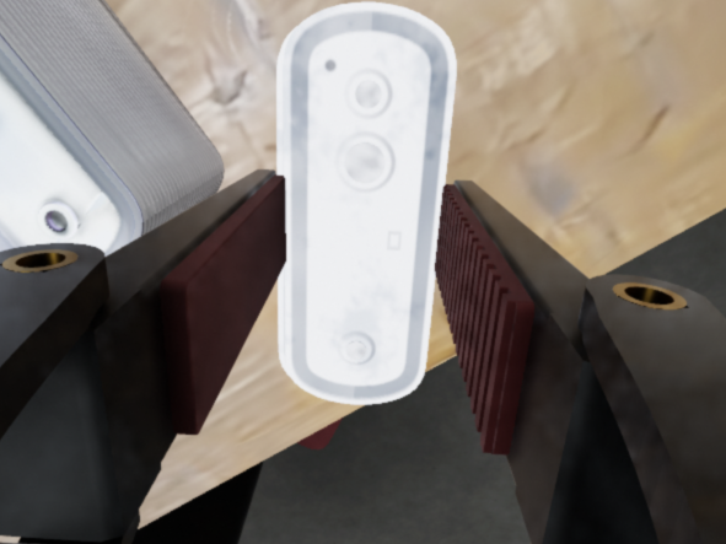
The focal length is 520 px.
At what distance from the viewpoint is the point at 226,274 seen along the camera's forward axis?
7.6 centimetres

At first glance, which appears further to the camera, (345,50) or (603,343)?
(345,50)

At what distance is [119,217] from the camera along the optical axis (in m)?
0.117

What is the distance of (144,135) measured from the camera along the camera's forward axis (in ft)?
0.440

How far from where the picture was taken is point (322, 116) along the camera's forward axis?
117mm

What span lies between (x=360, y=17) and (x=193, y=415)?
0.283ft

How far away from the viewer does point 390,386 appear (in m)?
0.142

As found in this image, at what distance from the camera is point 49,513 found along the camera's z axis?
0.052 m

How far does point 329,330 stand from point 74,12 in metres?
0.107

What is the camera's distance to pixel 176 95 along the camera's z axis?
0.167 metres

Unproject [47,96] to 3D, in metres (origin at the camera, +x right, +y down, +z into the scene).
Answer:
(-0.065, -0.036, 0.106)

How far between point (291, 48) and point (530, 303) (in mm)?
80

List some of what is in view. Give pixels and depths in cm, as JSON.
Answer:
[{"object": "white plate", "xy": [391, 257], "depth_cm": 12.9}]

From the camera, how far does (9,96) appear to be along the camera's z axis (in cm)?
10.8

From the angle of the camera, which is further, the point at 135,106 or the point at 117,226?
the point at 135,106

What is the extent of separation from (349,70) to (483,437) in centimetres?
8.2

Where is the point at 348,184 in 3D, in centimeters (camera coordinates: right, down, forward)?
(-0.3, -2.1, 12.2)

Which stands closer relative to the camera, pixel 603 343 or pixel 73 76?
pixel 603 343
